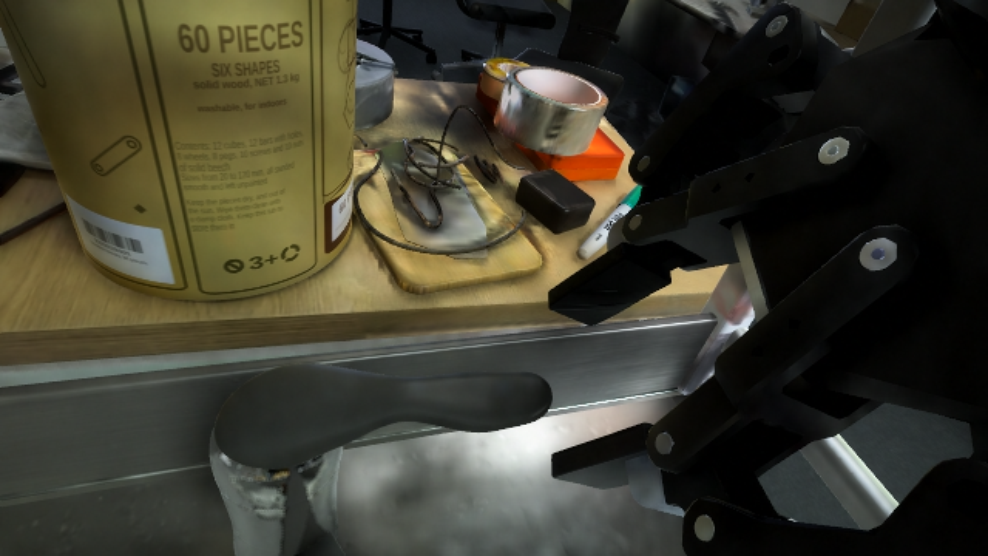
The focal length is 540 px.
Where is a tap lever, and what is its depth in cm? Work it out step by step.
Pixel: (320, 417)
Opposite edges: (214, 428), (532, 373)
Size in the image = √((532 − 214)² + (428 − 373)²) = 323 px
True size ≈ 10.9 cm
Distance = focal length × true size ÷ size in the image = 540 × 10.9 ÷ 323 = 18.2 cm
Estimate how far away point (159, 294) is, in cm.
33.5
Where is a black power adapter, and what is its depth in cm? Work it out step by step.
Pixel: (576, 209)
Opposite edges: (521, 177), (584, 224)
Size in the image = √((584 − 521)² + (224 − 177)²) = 79 px
True size ≈ 7.0 cm
Distance = focal length × true size ÷ size in the image = 540 × 7.0 ÷ 79 = 47.8 cm
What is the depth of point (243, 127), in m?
0.28
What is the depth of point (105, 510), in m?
0.25
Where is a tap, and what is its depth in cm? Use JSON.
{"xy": [266, 498], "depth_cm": 18.2}
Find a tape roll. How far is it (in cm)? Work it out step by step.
Pixel: (567, 118)
Opposite edges: (501, 95), (597, 127)
Size in the image = √((597 − 501)² + (127 − 95)²) = 101 px
True size ≈ 9.6 cm
Distance = focal length × true size ÷ size in the image = 540 × 9.6 ÷ 101 = 51.3 cm
